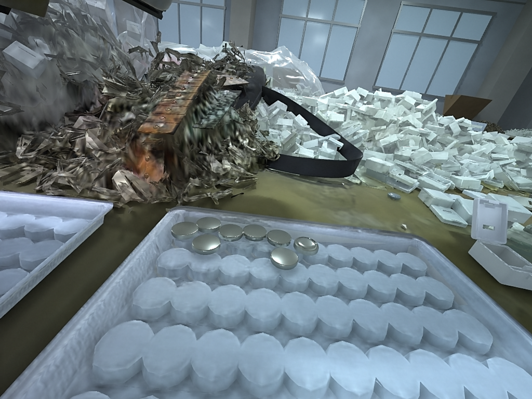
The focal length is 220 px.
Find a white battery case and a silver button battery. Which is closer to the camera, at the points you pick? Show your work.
White battery case: at (492, 260), depth ≈ 12.2 cm
Silver button battery: at (283, 262), depth ≈ 8.4 cm
Comparison: 8.4 < 12.2
Closer to the camera: silver button battery
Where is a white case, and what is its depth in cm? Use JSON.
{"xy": [434, 177], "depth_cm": 25.1}
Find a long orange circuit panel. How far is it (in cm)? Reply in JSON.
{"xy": [168, 118], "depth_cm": 13.5}
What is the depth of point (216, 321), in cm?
6.5
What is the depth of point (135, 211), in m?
0.125
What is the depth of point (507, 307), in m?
0.102
